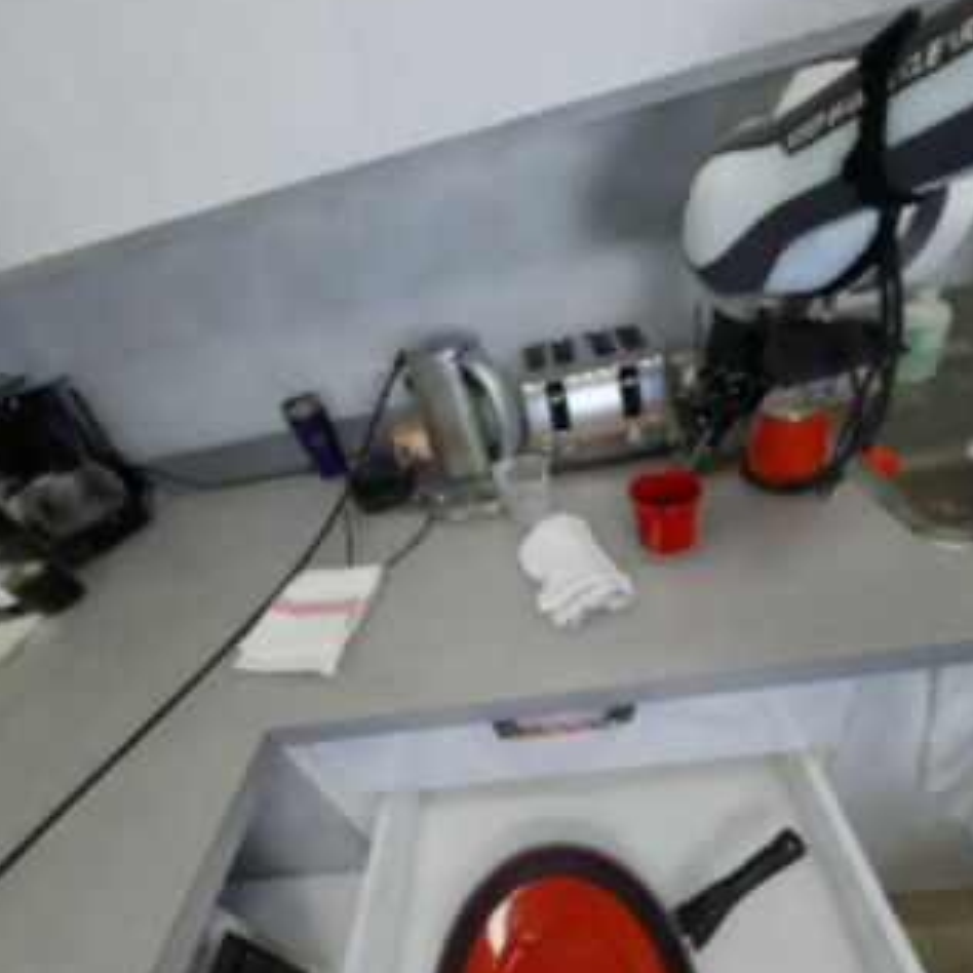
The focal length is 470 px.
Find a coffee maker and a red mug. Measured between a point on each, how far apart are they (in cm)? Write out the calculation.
Coffee maker: pixel (50, 494), depth ≈ 91.6 cm
Red mug: pixel (678, 497), depth ≈ 64.6 cm
Offset in the image plane ≈ 114.0 cm
Depth offset = 91.6 − 64.6 = 27.0 cm
Distance = √(offset in the image plane² + depth offset²) = √(114.0² + 27.0²) = 117.2 cm
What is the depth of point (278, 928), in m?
0.728
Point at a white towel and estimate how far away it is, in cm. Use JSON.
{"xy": [586, 574], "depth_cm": 56.9}
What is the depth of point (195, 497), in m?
1.120
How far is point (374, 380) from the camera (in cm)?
92.0
